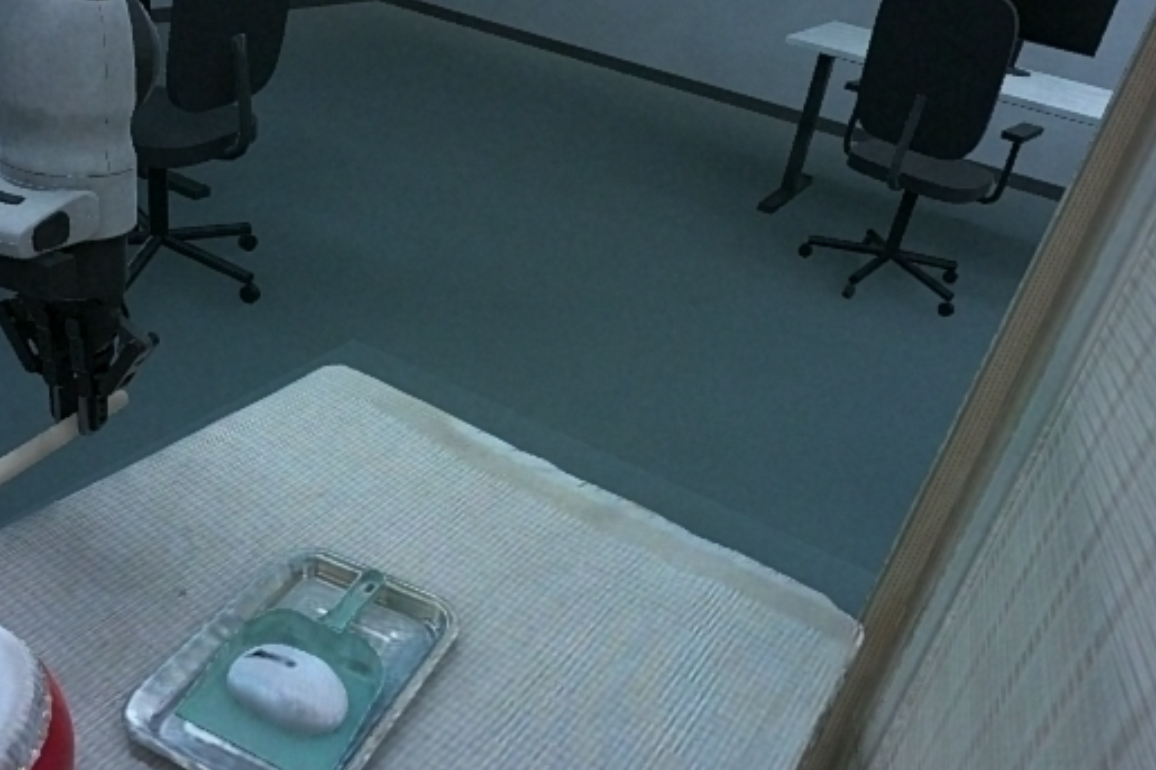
* **the green dustpan at (207, 692) to the wooden drumstick at (3, 470) dist:** 24.1 centimeters.
* **the white computer mouse at (272, 683) measured length:** 10.4 centimeters.
